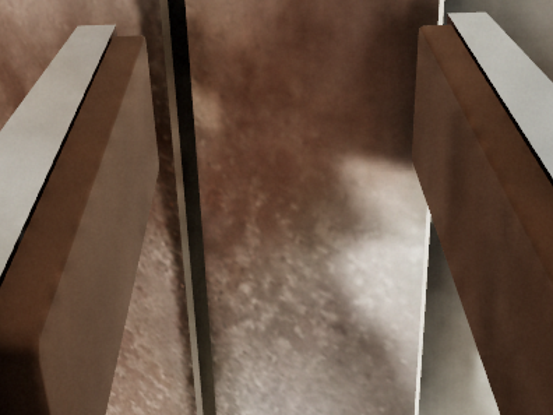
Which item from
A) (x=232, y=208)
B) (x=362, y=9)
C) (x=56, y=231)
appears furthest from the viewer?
(x=232, y=208)

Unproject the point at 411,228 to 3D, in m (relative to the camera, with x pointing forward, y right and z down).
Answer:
(0.119, 0.019, 0.003)

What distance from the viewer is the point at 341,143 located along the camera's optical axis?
0.12 metres

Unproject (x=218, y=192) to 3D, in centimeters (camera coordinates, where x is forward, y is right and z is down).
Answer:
(13.3, -0.9, -0.2)

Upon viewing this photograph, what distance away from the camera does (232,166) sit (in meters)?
0.13

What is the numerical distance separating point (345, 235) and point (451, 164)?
0.188 feet

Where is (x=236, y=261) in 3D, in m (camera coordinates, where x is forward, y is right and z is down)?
(0.139, -0.007, 0.009)

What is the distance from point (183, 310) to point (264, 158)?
39 millimetres

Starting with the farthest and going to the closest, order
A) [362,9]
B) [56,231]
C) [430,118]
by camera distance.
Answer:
1. [362,9]
2. [430,118]
3. [56,231]

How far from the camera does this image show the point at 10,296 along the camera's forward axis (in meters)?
0.04

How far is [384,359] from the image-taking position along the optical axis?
134 mm

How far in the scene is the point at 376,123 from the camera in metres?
0.11

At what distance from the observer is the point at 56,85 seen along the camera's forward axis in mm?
69

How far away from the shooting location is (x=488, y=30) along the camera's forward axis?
7.7 centimetres

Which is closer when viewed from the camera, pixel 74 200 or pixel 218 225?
pixel 74 200

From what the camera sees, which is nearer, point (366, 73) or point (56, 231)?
point (56, 231)

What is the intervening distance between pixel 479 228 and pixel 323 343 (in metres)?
0.08

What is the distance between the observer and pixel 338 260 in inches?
5.05

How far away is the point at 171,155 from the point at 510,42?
0.232ft

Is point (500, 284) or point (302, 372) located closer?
point (500, 284)

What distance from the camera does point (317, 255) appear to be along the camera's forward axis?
0.426 feet

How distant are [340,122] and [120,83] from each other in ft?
0.17
